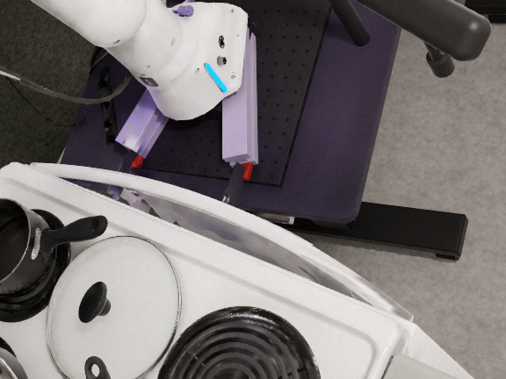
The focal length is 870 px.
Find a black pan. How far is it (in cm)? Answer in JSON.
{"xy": [8, 268], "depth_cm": 138.3}
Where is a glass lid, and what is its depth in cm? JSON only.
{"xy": [140, 303], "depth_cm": 122.3}
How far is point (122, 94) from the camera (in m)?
1.65
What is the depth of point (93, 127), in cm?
165.3
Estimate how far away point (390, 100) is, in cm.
221.7
